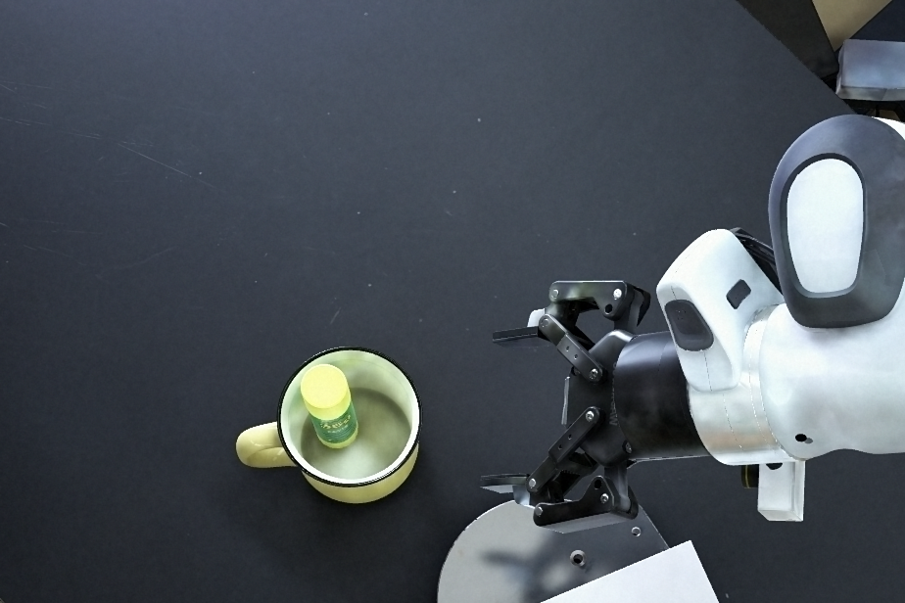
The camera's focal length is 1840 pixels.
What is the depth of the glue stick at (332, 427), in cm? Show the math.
True size ≈ 2.8 cm
Endpoints: (316, 432), (356, 420)
Size in the image = sqrt((356 - 316)^2 + (432 - 420)^2) = 42 px
Depth = focal length * true size / size in the image = 1840 * 2.8 / 42 = 122.7 cm
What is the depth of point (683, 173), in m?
1.351
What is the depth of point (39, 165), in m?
1.345
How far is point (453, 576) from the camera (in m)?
1.249
